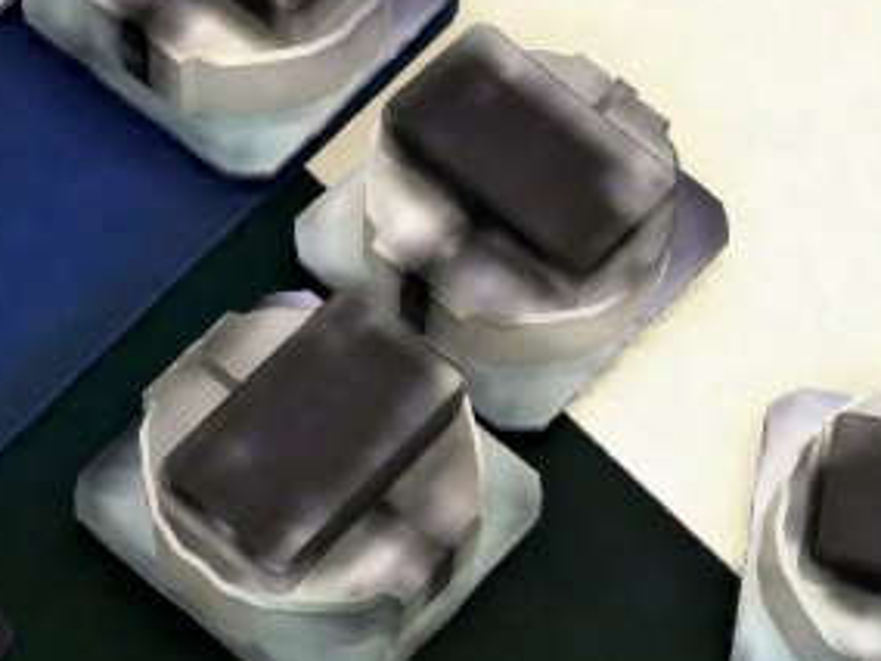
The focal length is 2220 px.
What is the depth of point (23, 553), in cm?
30.2
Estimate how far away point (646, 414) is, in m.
0.321
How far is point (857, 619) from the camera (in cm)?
29.4
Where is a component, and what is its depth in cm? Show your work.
Location: (553, 228)
Edge pixels: (385, 105), (642, 328)
Size in pixels = √((642 - 385)² + (328 - 105)²) = 340 px
Real size ≈ 4.9 cm
Depth = focal length × real size / size in pixels = 2220 × 4.9 / 340 = 32.0 cm
